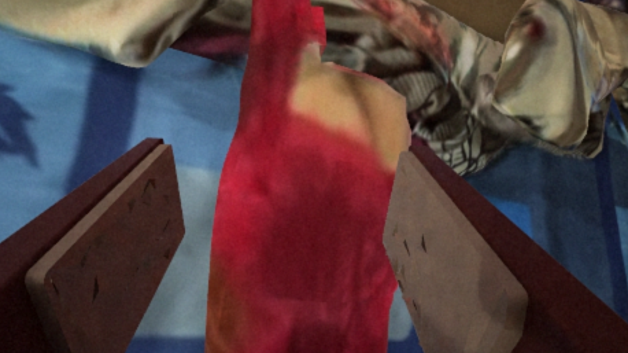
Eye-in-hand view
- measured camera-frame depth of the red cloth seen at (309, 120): 5 in
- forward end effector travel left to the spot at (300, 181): 2 in
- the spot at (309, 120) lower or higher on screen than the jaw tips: higher
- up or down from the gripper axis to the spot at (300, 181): down
